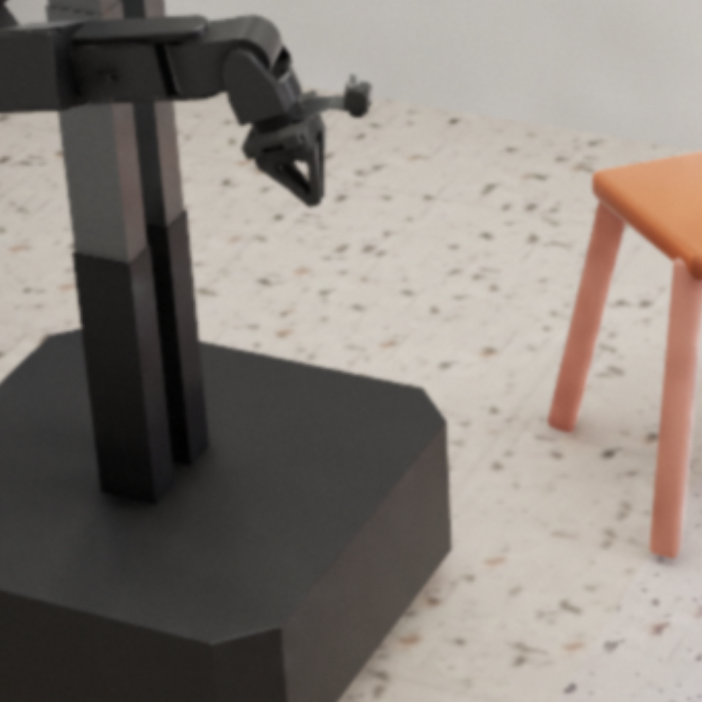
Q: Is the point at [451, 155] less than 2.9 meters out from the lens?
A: no
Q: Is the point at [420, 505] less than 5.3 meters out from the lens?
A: yes
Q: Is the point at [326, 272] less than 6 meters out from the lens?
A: yes
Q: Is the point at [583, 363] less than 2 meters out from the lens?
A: no
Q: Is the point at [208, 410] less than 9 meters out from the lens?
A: yes
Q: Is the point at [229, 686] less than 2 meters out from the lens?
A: no
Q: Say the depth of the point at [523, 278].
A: It's 4.60 meters away.
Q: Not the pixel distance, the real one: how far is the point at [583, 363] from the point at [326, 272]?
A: My estimate is 0.65 meters.
